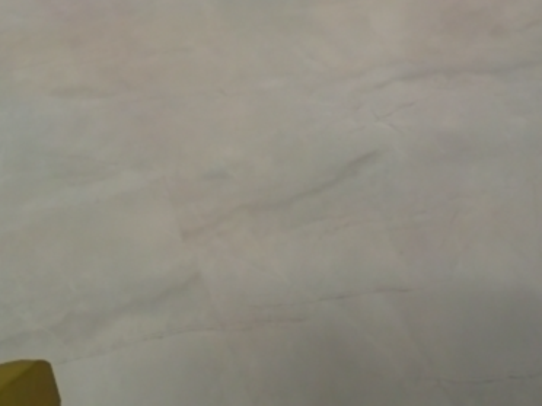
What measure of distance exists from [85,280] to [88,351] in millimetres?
31

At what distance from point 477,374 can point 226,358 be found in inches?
3.28

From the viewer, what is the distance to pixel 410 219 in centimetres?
19.7

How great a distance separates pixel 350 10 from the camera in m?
0.298

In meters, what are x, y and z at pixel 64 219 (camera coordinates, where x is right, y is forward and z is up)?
(-0.092, 0.230, -0.006)

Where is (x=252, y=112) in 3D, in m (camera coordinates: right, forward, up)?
(-0.009, 0.253, 0.047)

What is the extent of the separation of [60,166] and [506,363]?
21.6cm

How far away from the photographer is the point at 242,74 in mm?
275

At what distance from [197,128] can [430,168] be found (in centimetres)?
11.8

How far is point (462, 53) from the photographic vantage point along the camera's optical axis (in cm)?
25.5

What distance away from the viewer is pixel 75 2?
363 mm

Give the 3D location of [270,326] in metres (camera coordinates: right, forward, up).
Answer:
(0.000, 0.180, -0.044)

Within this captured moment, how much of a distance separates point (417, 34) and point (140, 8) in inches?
7.61

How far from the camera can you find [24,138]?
271 mm

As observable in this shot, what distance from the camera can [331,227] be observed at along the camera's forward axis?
20.1cm

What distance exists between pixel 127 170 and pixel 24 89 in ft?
0.366

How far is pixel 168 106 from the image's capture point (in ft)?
0.879

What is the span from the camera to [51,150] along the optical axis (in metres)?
0.261

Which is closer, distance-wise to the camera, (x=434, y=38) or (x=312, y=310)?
(x=312, y=310)
